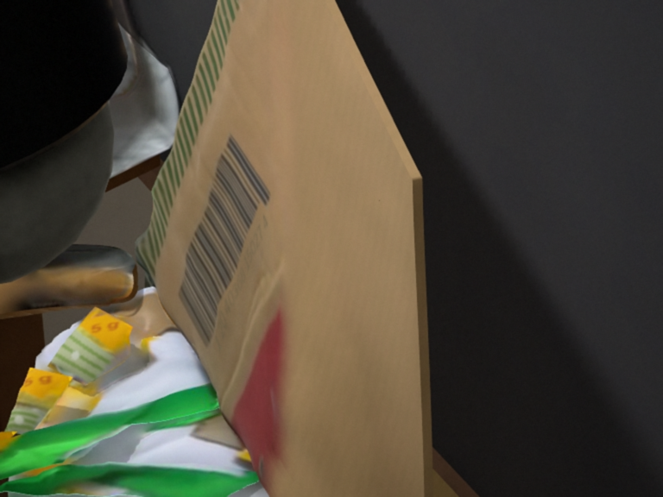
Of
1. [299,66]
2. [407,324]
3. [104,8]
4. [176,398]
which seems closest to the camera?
[104,8]

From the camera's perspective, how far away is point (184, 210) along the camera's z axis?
1036mm

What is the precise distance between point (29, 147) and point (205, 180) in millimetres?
485

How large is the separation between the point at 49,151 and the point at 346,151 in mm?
344

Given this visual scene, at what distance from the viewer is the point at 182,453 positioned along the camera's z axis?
3.378 feet

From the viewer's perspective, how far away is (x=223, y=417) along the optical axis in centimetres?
105.0

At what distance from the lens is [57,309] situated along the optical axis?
1.08m

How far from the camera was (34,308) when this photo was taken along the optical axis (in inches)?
42.02

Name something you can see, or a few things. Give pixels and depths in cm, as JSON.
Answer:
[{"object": "large cardboard box", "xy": [280, 116], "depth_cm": 93.4}]

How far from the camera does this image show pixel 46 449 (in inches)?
39.24

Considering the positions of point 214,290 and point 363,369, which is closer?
point 363,369

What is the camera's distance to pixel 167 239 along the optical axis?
106.6cm

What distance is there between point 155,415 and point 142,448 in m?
0.02

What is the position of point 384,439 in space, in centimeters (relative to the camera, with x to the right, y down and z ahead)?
(2.3, 8.2, 90.7)

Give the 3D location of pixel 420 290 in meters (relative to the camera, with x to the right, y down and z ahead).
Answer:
(0.035, 0.016, 0.826)

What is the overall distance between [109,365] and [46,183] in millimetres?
518

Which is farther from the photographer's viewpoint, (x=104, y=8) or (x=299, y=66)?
(x=299, y=66)

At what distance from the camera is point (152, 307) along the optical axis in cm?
108.8
